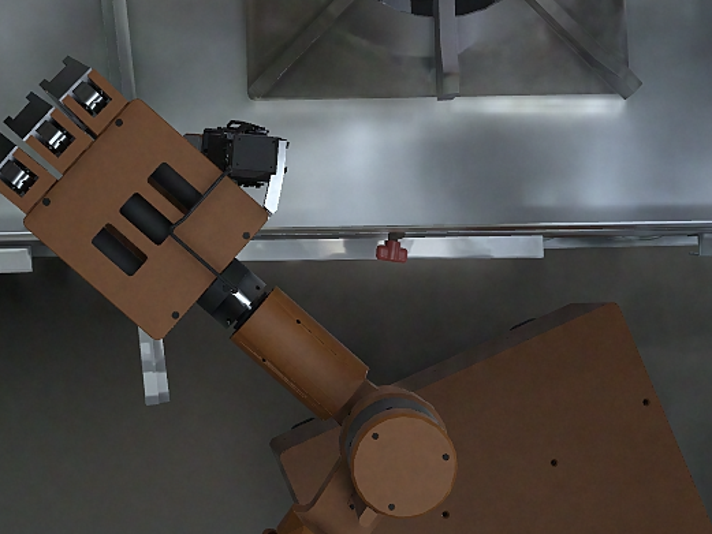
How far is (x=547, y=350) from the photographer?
154.6 centimetres

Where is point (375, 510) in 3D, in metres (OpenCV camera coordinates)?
(0.012, 0.149, 0.608)

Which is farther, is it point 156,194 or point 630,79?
point 630,79

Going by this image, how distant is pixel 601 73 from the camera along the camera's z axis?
0.948 m

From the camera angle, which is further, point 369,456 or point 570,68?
point 570,68

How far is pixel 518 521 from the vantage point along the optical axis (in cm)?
152.5

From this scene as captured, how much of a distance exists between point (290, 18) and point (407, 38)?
111 mm

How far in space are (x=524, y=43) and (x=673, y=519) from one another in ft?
3.066

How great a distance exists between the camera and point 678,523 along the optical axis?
1573 mm

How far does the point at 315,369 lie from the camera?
26.41 inches

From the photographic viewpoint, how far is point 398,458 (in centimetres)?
60.6

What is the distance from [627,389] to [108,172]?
1.111 meters

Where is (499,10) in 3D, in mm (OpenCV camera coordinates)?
(134, -241, 938)

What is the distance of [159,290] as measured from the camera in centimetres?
66.4

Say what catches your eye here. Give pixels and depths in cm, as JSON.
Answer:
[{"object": "burner grate", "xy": [369, 48], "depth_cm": 91.2}]

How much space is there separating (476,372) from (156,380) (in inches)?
30.18

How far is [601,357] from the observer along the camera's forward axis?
156.2 centimetres

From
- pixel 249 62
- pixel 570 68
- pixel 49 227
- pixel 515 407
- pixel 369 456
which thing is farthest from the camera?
pixel 515 407
